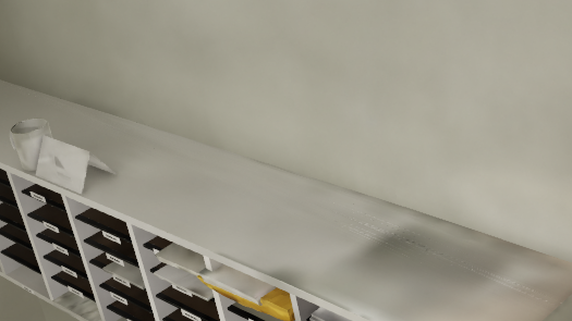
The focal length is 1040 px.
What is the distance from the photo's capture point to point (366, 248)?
188.2cm

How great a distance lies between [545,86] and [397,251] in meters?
0.420

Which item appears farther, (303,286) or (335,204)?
(335,204)

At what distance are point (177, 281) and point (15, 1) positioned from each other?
3.454 ft

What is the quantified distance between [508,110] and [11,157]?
133.8cm

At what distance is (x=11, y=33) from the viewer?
288.6cm

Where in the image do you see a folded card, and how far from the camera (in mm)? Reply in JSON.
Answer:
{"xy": [70, 170], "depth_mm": 2325}

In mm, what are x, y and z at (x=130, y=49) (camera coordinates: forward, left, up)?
(2466, 368, 263)

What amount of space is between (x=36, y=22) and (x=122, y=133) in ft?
1.448

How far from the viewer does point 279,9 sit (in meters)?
2.000

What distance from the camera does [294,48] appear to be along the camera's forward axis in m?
2.019

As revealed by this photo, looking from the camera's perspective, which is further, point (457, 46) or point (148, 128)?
point (148, 128)

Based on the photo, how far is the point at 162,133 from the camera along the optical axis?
250.7 cm

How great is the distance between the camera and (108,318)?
250.0cm

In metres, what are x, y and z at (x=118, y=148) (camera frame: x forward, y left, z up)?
(2.474, 0.398, 0.028)

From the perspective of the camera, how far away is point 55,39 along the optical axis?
2.717m

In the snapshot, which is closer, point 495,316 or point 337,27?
point 495,316

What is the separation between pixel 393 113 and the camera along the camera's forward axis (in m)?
1.896

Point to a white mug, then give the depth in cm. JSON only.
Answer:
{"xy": [24, 145], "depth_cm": 241.1}
